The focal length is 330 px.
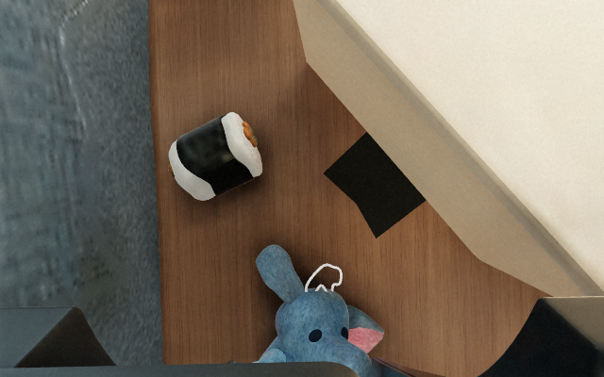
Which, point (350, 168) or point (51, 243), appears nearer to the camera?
point (51, 243)

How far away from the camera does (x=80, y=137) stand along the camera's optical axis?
0.131 m

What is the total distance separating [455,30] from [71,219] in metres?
0.139

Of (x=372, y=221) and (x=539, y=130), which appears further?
(x=372, y=221)

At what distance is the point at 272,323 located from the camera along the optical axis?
0.567 feet

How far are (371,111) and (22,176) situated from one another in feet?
0.404

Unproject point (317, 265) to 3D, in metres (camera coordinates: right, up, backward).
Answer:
(0.008, -0.040, -0.171)

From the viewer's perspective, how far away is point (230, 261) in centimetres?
17.5

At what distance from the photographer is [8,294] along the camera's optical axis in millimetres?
100

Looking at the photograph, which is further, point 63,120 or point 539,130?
point 63,120

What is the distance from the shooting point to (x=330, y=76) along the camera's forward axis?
0.484 ft

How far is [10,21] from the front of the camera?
0.104 meters

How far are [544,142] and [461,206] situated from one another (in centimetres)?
5.8

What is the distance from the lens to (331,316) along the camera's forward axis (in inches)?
5.66

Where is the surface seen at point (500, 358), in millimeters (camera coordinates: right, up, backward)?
(35, -30, -59)

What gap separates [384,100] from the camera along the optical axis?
107 mm

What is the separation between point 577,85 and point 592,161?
0.015m

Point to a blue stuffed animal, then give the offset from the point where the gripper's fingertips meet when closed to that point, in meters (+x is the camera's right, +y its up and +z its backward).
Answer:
[329,329], offset (0.011, 0.019, 0.005)
